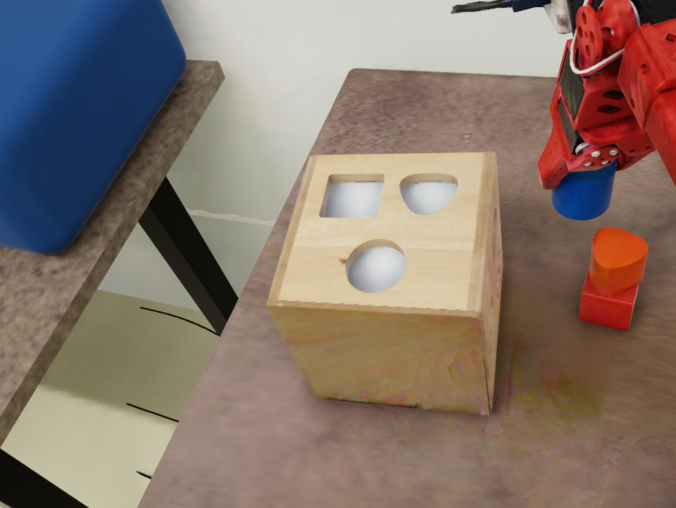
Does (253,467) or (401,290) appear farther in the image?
(253,467)

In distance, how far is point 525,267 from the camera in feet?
1.996

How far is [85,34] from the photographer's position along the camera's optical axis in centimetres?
70.4

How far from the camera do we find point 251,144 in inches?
40.74

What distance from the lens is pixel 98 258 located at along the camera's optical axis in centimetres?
72.4

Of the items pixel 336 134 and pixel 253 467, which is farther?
pixel 336 134

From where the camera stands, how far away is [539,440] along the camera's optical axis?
0.518m

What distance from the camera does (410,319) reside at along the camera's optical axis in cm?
44.5

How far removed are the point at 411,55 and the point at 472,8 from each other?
0.399 m

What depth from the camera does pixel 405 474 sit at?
1.719ft

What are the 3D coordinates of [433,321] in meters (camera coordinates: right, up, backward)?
(0.059, -0.042, -0.442)

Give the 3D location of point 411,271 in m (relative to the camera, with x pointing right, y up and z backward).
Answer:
(0.047, -0.011, -0.458)

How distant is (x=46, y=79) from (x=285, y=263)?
1.143ft

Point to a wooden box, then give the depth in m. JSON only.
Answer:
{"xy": [402, 243], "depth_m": 0.473}

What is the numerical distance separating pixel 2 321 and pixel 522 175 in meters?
0.525

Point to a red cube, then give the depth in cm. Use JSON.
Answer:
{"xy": [612, 312], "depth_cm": 54.1}

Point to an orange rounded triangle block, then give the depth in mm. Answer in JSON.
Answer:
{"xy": [624, 255], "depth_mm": 510}

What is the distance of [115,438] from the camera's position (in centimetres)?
144.3

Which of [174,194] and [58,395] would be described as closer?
[174,194]

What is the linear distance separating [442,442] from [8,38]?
1.895 ft
